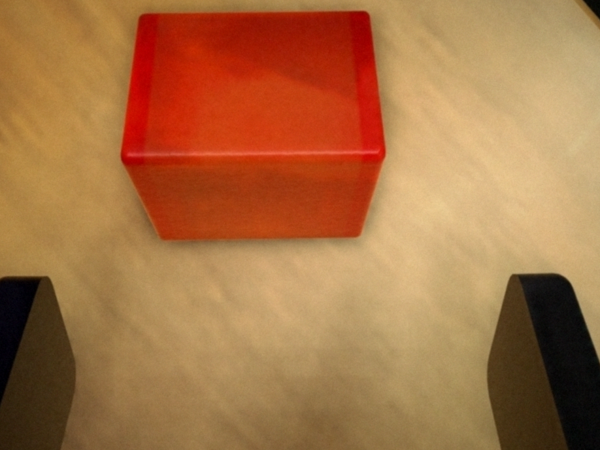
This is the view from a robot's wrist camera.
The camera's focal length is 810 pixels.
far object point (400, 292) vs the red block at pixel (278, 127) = point (400, 292)
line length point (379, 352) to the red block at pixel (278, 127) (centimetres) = 5.6
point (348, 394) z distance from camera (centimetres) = 15.3
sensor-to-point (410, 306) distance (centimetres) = 15.4
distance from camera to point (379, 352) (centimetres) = 15.3
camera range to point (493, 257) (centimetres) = 15.4
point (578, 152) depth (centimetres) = 15.5
